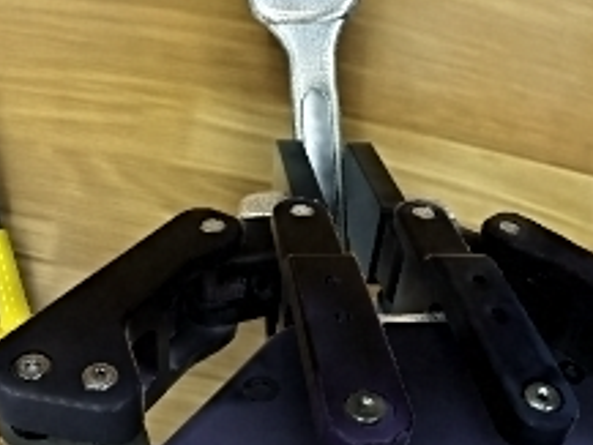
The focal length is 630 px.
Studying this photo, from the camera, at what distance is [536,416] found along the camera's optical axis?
0.076 meters

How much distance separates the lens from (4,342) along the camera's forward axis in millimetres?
82

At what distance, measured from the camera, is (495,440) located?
3.17 inches

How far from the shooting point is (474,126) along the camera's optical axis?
0.715 feet

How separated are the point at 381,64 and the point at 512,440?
16.1 centimetres

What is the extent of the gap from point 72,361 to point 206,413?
2.0 centimetres

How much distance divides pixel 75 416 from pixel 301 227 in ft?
0.188

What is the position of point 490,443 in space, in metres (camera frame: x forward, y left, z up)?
(0.080, -0.027, -0.030)

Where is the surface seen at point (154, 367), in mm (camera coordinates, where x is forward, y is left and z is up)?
(107, 25, -26)

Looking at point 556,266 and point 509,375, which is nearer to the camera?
point 509,375

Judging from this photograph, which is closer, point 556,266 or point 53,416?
point 53,416

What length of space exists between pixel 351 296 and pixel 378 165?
69 millimetres

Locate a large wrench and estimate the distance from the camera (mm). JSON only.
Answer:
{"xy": [307, 12], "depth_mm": 182}

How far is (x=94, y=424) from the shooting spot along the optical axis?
7.6cm

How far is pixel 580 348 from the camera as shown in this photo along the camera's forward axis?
125 millimetres

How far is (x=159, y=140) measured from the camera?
204 mm

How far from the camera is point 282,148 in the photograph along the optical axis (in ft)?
0.526
